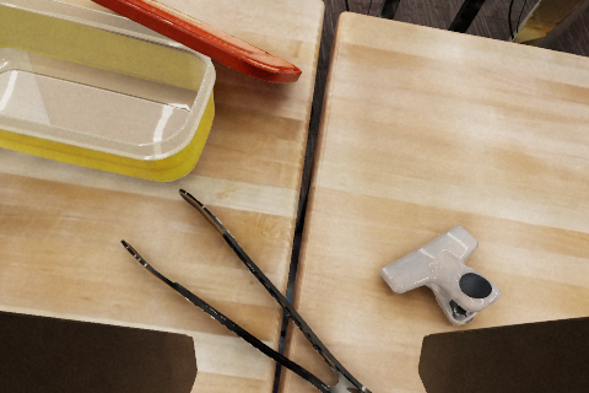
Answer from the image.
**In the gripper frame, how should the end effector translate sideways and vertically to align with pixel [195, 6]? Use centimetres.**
left: 11.6 cm, up: 15.0 cm

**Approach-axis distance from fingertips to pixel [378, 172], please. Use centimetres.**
24.8 cm

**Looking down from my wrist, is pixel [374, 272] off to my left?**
no

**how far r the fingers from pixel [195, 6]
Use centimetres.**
41.4 cm

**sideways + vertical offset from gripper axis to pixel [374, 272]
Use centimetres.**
right: 6.3 cm, down: 8.2 cm

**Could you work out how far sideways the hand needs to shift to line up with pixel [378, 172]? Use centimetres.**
right: 7.5 cm

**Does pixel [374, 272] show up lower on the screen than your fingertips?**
no

